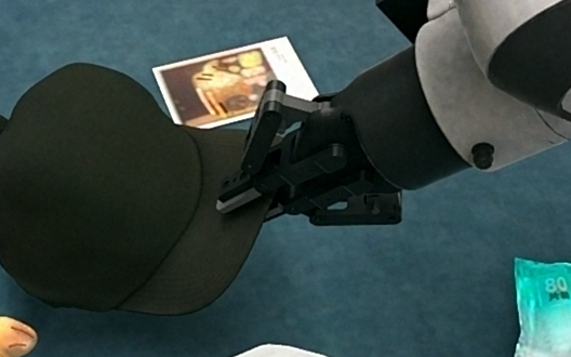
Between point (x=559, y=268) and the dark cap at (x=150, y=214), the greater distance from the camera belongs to point (x=559, y=268).
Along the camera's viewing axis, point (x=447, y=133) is 0.435 m out.
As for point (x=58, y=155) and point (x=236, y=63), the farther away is point (x=236, y=63).
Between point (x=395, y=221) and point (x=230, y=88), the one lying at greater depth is point (x=230, y=88).
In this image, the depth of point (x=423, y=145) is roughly 0.450 m.
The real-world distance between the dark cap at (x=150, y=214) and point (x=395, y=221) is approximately 0.162 m.
